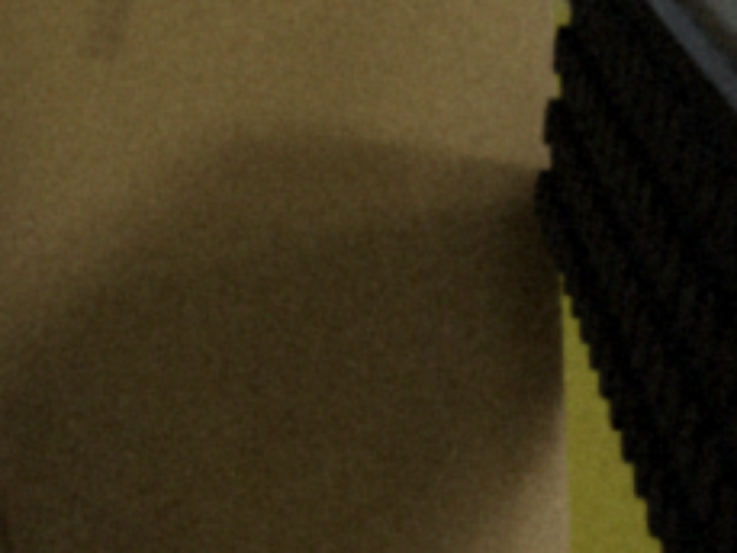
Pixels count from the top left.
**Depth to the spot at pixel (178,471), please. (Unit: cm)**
That's 11.3 centimetres.

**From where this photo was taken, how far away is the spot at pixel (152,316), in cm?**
Its depth is about 12.3 centimetres.

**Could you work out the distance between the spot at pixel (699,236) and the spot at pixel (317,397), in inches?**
Estimated: 1.5 inches.

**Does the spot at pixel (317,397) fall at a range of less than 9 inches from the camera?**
yes

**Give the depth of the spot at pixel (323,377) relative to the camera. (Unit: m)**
Roughly 0.120 metres from the viewpoint.

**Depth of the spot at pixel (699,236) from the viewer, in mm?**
87 millimetres, roughly.

